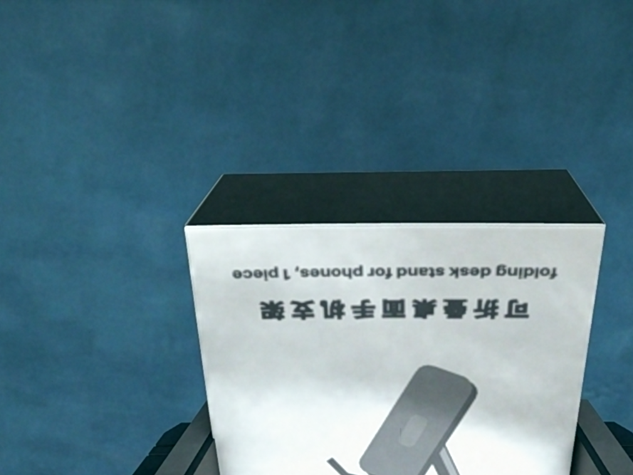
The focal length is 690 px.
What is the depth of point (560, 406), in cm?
12.4
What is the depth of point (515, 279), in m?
0.11
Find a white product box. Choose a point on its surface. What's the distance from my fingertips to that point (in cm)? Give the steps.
Where the fingertips would meet: at (394, 440), depth ≈ 15.3 cm
White product box: at (333, 351), depth ≈ 12.2 cm
Forward = object depth − fingertip depth = 12.2 − 15.3 = -3.1 cm
Right of the fingertips ≈ -1.2 cm
Down from the fingertips ≈ -2.3 cm
Distance = √(forward² + right² + down²) = √((-3.1)² + (-1.2)² + (-2.3)²) = 4.0 cm
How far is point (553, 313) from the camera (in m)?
0.12
